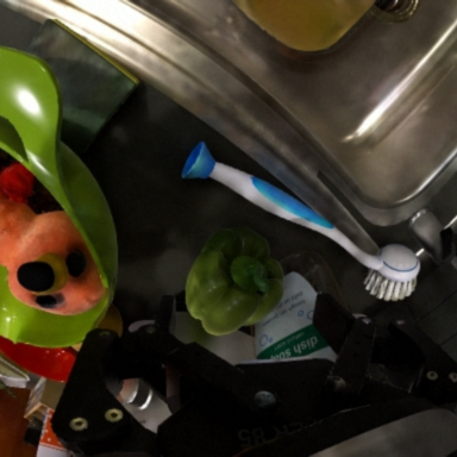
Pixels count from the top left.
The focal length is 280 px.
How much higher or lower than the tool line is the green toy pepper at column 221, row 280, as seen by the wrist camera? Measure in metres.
Up: 0.009 m.

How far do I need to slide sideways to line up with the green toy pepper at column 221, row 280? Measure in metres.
Left: 0.013 m.

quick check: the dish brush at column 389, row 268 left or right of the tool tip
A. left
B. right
B

